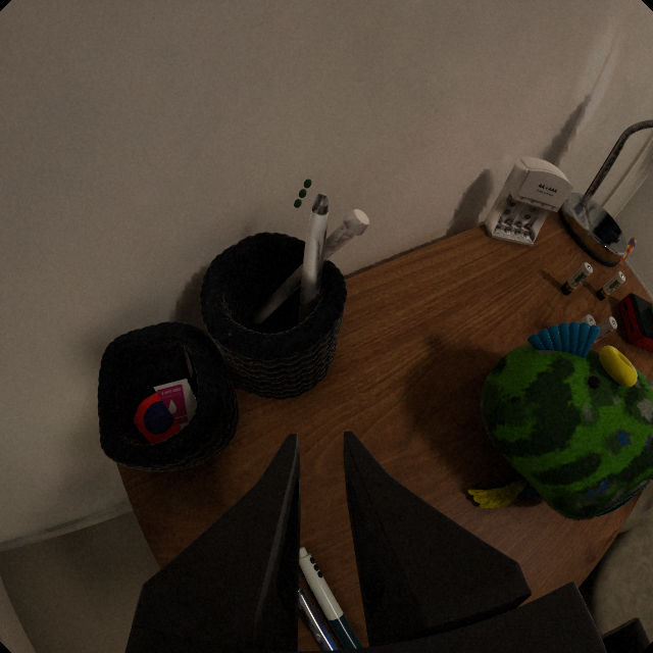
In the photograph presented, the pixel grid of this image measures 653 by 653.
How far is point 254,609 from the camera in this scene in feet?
0.10

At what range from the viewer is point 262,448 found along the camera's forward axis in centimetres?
21.0

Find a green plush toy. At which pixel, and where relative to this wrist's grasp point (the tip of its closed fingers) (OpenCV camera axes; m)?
(545,417), offset (0.125, 0.009, 0.035)

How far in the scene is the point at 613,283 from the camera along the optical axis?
270 mm

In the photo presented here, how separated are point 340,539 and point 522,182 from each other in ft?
1.17

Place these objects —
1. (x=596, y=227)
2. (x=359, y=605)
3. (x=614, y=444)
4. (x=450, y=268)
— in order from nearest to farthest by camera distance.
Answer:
(x=614, y=444)
(x=359, y=605)
(x=450, y=268)
(x=596, y=227)

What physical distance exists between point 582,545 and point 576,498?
137 millimetres

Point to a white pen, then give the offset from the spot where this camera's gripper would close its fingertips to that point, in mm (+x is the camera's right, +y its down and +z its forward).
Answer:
[315,253], offset (-3, -79, 49)

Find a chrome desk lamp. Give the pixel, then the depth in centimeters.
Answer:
(580,211), 33.8 centimeters

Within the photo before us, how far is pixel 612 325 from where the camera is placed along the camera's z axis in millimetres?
222

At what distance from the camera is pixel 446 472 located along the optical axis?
207 mm

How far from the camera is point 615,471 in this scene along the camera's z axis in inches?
4.35

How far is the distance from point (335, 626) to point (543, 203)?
0.43 m

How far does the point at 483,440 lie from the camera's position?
0.22m

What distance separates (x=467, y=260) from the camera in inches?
12.04

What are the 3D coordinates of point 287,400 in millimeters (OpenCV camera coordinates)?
(-29, 55, 228)

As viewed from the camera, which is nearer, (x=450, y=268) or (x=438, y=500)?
(x=438, y=500)

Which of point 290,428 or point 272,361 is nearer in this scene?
point 272,361

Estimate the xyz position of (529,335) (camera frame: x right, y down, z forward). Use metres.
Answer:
(0.203, 0.009, 0.268)

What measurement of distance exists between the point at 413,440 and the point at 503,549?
0.13 m
